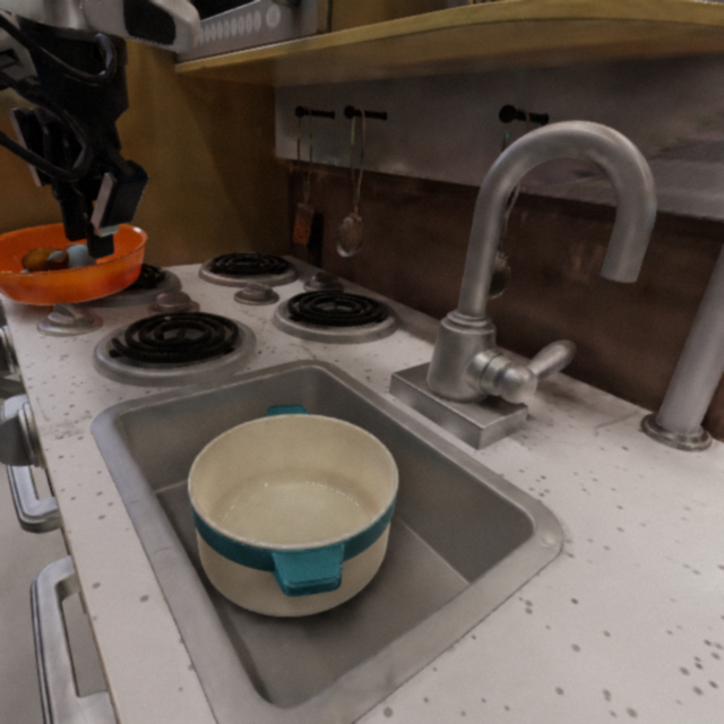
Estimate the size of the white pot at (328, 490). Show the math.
Physical span ≈ 13.3 cm
Edges: (266, 614), (307, 411)
Span in the image = √((307 − 266)² + (614 − 411)²) = 207 px
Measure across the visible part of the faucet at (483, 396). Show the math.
Physical span ≈ 8.3 cm
Edges: (433, 349), (520, 430)
Span in the image = √((520 − 433)² + (430 − 349)²) = 119 px
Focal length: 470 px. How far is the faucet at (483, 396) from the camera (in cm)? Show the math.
Distance = focal length × physical span ÷ span in the image = 470 × 8.3 ÷ 119 = 32.8 cm
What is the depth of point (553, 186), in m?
0.37
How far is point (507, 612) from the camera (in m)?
0.20
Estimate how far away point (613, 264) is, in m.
0.25
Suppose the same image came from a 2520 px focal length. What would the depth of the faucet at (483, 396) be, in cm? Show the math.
Distance = focal length × physical span ÷ span in the image = 2520 × 8.3 ÷ 119 = 175.8 cm
